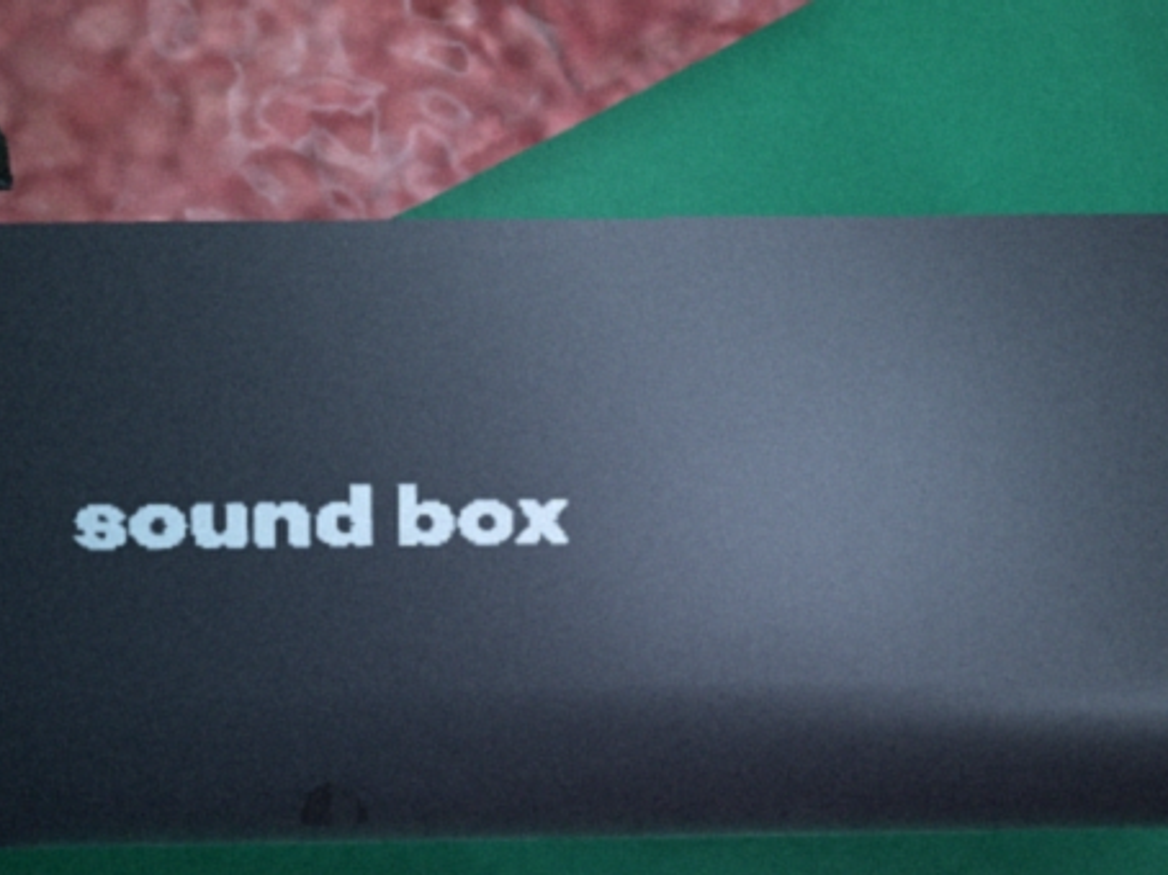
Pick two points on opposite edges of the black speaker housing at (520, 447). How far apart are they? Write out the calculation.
True size: about 6.1 cm
Opposite edges: (519, 219), (524, 841)
Size in the image = sqrt((524 - 519)^2 + (841 - 219)^2) = 622 px
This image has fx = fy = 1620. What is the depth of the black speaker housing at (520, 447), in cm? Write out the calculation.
Depth = focal length * true size / size in the image = 1620 * 6.1 / 622 = 15.9 cm
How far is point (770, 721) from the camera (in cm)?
15.4
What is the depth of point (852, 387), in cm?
15.3
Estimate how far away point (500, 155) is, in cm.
25.1
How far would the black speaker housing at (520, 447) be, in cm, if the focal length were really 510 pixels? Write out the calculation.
Depth = focal length * true size / size in the image = 510 * 6.1 / 622 = 5.0 cm
